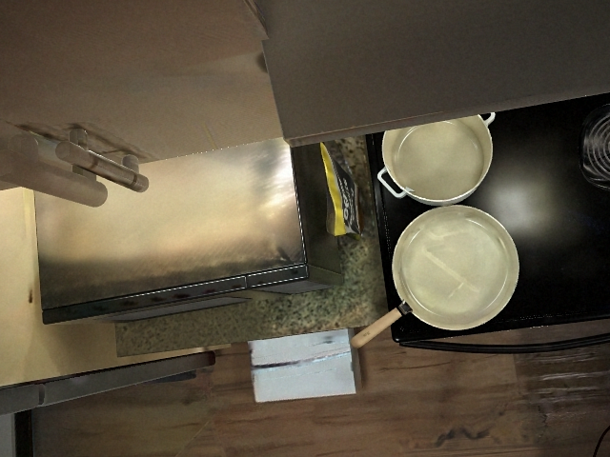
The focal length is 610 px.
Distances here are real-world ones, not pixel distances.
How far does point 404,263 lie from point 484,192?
25.6cm

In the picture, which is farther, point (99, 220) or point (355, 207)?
point (355, 207)

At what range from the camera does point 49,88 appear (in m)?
0.76

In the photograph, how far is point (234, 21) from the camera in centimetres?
64.5

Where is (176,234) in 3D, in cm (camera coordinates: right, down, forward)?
(-27.7, 1.3, 132.9)

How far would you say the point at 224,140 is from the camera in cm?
102.8

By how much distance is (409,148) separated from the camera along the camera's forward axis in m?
1.50

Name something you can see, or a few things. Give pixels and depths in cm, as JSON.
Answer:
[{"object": "frying pan", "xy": [433, 263], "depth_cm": 145.4}]

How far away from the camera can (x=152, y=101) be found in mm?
831

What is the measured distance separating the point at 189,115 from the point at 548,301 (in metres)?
0.94

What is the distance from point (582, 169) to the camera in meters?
1.43

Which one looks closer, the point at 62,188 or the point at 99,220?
the point at 62,188

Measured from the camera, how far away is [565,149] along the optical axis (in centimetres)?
142.5

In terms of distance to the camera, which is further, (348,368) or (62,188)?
(348,368)

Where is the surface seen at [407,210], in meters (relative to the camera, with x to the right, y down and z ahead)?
(0.251, -0.043, 1.492)

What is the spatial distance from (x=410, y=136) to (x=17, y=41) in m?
1.03

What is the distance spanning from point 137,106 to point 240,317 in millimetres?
884

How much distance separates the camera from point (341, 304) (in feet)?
5.13
